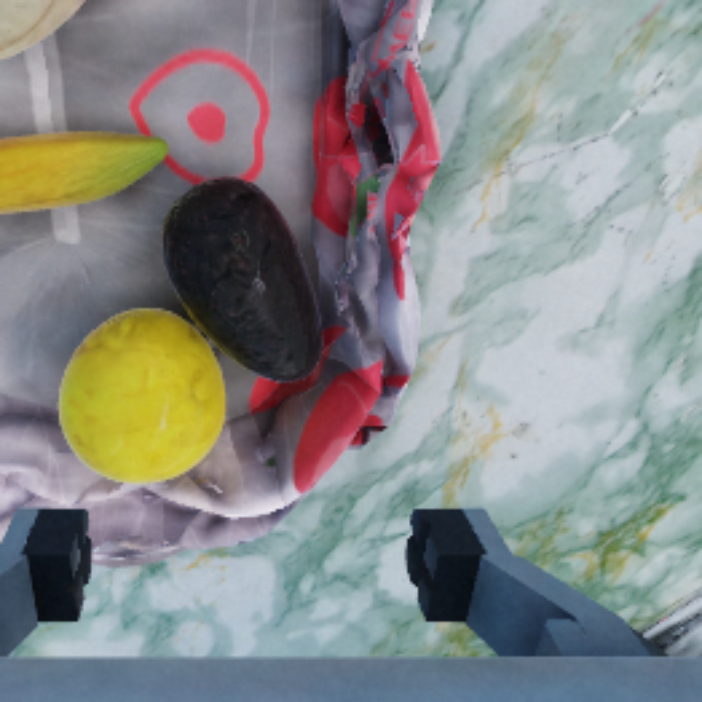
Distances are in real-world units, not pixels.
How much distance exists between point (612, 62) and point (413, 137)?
0.304ft

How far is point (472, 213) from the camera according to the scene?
285 millimetres

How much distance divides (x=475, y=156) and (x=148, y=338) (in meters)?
0.15

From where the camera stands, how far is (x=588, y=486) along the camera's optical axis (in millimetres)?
355

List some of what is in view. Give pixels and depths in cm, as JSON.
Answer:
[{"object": "dark avocado", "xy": [231, 296], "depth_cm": 22.6}, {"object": "yellow lemon", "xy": [113, 419], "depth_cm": 22.6}]

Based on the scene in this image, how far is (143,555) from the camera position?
0.32 meters

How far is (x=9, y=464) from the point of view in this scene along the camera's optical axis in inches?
10.06

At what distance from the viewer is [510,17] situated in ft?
0.85

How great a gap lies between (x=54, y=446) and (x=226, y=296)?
119mm

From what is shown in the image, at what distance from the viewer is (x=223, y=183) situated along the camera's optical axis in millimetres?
227

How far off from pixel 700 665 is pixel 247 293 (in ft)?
0.55

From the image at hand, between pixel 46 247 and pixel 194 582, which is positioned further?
pixel 194 582

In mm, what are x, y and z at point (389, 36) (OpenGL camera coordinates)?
(9, 100, -216)

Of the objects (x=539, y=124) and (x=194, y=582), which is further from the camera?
(x=194, y=582)

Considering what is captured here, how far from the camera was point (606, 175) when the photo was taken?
0.29 meters

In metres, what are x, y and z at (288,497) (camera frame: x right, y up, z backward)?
(-0.030, -0.063, -0.271)

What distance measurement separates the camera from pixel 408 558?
5.72 inches
